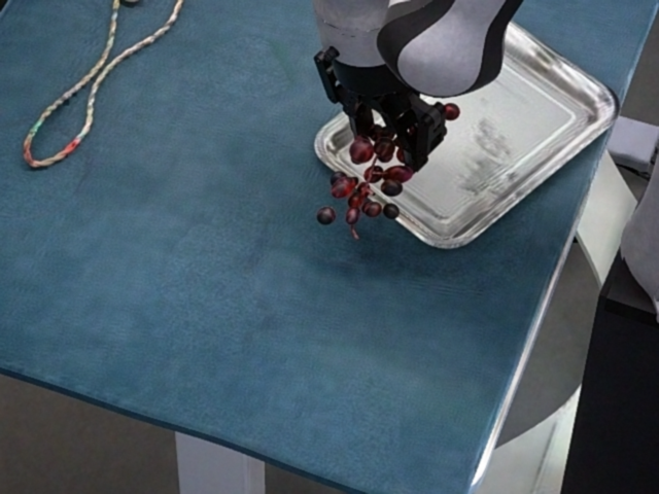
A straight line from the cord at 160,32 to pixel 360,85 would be 0.36 m long.
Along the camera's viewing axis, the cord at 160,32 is 2.16 m out.
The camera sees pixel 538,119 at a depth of 2.10 m.
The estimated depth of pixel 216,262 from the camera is 2.00 m.
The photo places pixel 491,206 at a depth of 2.04 m.
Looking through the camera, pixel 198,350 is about 1.94 m away.
